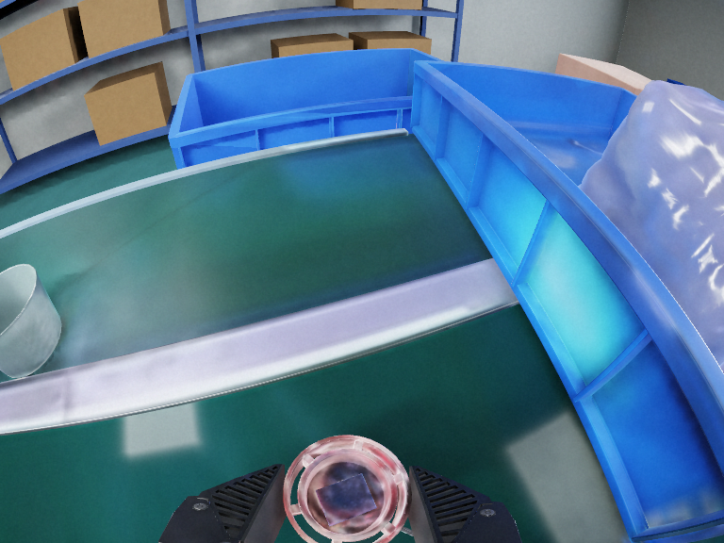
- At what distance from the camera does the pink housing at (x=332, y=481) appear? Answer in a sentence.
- Measured from the camera, the pink housing at (x=332, y=481) is 6.0 inches away.
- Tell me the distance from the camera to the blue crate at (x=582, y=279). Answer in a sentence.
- The depth of the blue crate at (x=582, y=279) is 8.3 inches.
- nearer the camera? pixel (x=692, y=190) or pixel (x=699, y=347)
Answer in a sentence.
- Checking pixel (x=692, y=190) against pixel (x=699, y=347), the one with less depth is pixel (x=699, y=347).
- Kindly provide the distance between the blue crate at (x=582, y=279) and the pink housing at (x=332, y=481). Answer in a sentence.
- From the blue crate at (x=582, y=279) to the pink housing at (x=332, y=481) it is 7.5 inches.
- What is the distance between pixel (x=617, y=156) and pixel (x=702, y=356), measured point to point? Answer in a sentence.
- The straight-line distance between pixel (x=617, y=156) and pixel (x=702, y=356) is 5.2 inches.
